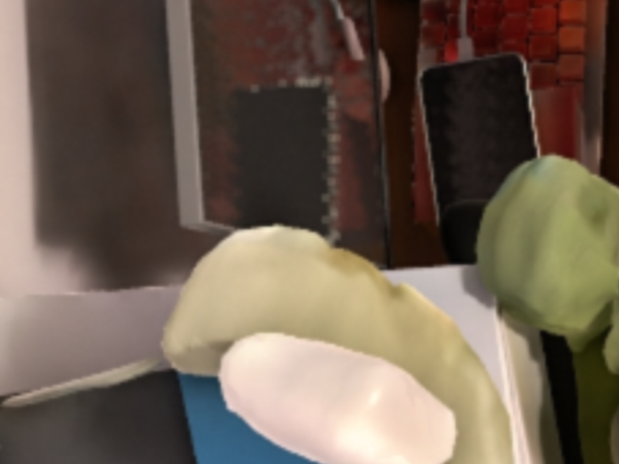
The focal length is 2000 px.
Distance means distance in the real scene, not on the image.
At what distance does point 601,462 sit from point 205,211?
23.2 centimetres

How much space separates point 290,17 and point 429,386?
1.345ft

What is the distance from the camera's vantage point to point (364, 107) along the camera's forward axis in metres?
1.278

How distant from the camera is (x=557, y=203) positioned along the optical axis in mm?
840

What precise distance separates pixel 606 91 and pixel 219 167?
0.436m

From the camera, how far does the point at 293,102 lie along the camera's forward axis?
3.741 ft

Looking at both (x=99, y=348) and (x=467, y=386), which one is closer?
(x=467, y=386)

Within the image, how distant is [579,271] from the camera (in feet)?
2.771

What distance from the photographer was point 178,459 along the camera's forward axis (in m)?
0.848

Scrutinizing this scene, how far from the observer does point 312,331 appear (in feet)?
2.635

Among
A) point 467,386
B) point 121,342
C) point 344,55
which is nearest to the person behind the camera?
point 467,386

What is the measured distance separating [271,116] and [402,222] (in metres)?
0.315

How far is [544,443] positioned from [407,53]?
0.541 metres

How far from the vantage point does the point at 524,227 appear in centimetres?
84.4

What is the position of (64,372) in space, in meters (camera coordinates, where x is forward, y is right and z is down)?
(0.920, -0.113, 0.064)

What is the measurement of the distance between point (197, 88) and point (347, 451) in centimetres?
30.5

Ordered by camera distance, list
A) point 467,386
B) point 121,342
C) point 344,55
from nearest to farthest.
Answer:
point 467,386 → point 121,342 → point 344,55

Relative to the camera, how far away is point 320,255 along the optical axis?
0.806 metres

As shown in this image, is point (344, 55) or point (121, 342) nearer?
point (121, 342)

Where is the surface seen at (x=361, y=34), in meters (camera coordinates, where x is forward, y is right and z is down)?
(1.289, 0.033, -0.128)

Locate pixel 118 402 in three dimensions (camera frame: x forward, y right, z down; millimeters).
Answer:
(858, -82, 73)

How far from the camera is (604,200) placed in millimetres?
851
